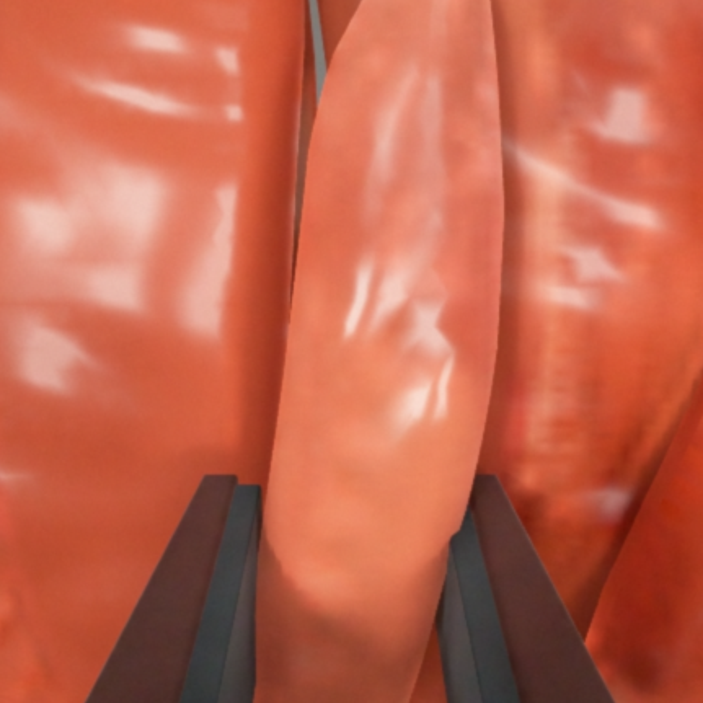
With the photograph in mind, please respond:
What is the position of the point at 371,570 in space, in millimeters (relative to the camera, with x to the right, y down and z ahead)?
(2, 23, 108)

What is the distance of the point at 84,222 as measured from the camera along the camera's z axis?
0.14 meters

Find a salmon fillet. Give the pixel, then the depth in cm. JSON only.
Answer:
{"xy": [344, 454], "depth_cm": 10.6}

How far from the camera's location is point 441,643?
0.398 ft

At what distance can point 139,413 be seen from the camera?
142mm

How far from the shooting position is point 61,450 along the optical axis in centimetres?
14.3

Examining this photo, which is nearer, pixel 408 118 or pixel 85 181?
pixel 408 118

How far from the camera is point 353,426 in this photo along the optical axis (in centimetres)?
10.5

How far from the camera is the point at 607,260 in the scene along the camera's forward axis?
0.12 m

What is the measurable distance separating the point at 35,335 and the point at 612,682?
88 mm

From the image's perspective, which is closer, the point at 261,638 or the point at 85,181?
the point at 261,638

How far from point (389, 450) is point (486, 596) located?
17 mm

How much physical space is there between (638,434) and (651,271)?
0.02 m

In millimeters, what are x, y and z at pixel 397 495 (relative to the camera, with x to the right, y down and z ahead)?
(5, 15, 105)

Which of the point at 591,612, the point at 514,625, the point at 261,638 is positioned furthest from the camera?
the point at 591,612

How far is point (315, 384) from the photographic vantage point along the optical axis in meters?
0.10

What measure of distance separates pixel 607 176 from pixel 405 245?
1.28 inches

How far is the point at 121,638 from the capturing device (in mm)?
91
